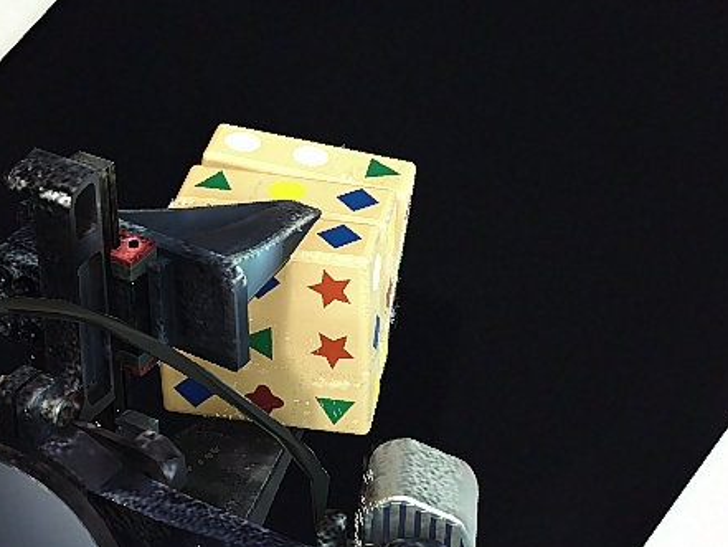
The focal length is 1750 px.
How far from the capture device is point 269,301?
45.0cm

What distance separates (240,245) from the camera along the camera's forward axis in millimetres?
437

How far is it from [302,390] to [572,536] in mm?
149

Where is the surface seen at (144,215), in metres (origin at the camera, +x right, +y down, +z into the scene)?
(-0.054, -0.014, 0.425)

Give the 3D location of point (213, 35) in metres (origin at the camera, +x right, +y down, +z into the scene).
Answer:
(-0.055, -0.087, 0.635)

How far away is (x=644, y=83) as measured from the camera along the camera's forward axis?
0.632m

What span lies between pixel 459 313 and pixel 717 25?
0.147 meters

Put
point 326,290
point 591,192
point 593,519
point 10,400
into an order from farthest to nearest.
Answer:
point 591,192 > point 593,519 > point 326,290 > point 10,400

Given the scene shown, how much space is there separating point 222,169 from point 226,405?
2.52 inches

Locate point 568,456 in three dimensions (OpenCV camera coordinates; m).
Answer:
(0.068, 0.061, 0.584)

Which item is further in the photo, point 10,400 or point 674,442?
point 674,442

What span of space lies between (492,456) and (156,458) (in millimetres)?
225

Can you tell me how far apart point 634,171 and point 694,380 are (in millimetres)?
78

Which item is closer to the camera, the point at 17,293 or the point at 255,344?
the point at 17,293

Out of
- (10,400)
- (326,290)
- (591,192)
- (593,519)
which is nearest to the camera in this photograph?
(10,400)

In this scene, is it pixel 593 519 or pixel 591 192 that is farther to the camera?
pixel 591 192

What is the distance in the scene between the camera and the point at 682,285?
1.988 ft

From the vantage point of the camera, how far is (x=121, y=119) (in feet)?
2.042

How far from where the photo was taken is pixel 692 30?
0.640 m

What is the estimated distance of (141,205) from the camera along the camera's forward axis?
2.005 ft

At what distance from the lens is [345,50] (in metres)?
0.634

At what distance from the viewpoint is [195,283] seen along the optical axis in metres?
0.383

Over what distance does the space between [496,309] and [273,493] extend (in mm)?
158
